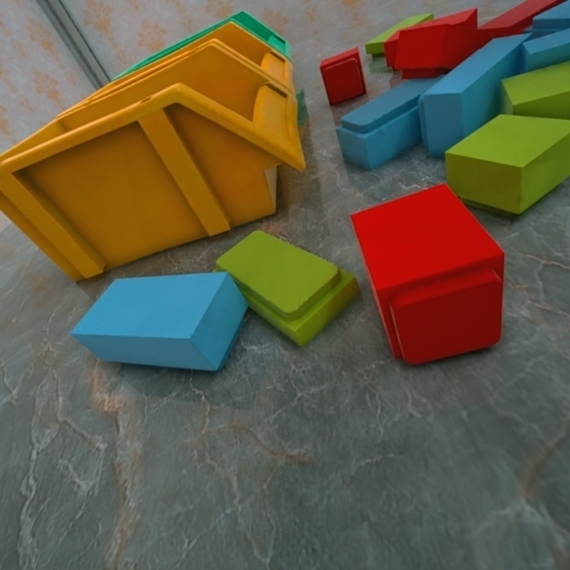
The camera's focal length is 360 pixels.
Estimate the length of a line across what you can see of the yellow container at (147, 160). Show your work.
Actual size ~ 18.6 cm
Edges: (25, 234), (297, 101)
Apparent size = sqrt((297 - 25)**2 + (234 - 101)**2) = 303 px
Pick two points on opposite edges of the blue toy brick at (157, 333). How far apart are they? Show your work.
Actual size ~ 3.7 cm
Edges: (154, 365), (163, 276)
Apparent size = sqrt((163 - 154)**2 + (365 - 276)**2) = 89 px
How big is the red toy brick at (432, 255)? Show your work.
Actual size ~ 5.1 cm
Edges: (412, 193), (465, 352)
Apparent size = sqrt((465 - 412)**2 + (352 - 193)**2) = 168 px
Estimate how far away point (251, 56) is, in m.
0.342
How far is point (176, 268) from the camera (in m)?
0.202
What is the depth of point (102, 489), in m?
0.116
